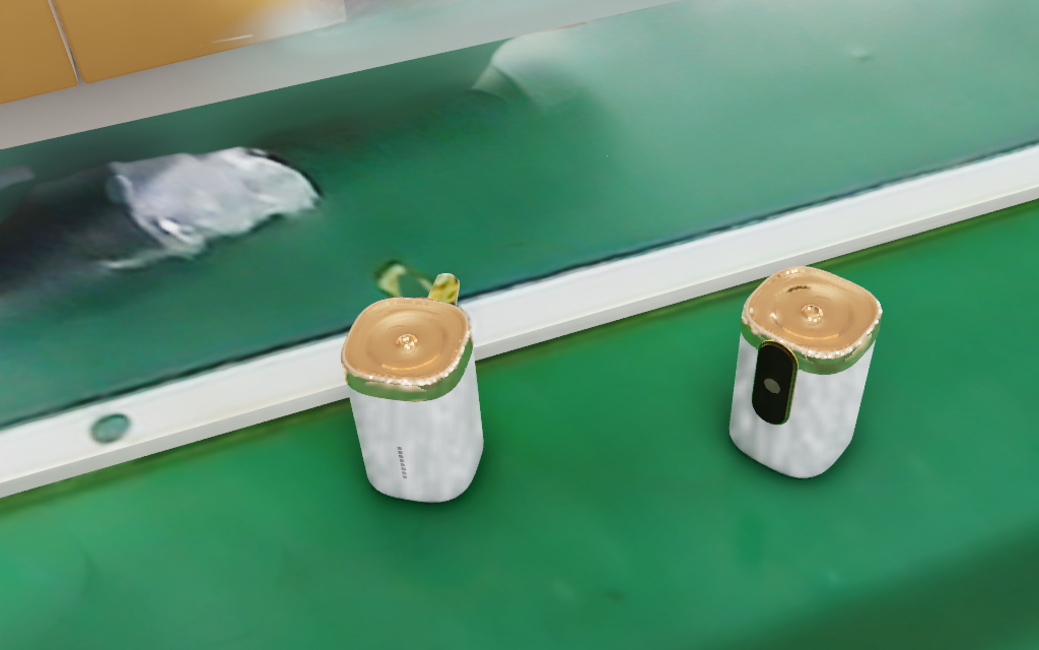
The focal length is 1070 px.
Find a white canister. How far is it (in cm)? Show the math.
Position in the image: (416, 402)
Opposite edges: (402, 297), (421, 501)
Apparent size = √((421 − 402)² + (501 − 297)²) = 205 px
True size ≈ 8.7 cm
Depth = focal length × true size / apparent size = 1070 × 8.7 / 205 = 45.4 cm
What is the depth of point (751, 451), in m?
0.464
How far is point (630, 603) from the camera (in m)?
0.418
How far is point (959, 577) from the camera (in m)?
0.419
